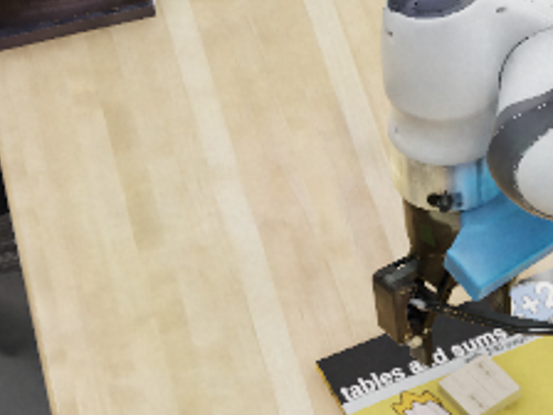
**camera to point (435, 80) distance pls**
Close to 1.66m.

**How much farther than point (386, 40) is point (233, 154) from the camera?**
About 0.49m further away.

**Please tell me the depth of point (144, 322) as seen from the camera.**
Looks like 2.03m.

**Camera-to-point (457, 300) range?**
2.03m or so.

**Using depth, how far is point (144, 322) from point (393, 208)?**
I'd say 0.24m.

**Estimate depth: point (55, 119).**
2.20m from the camera.

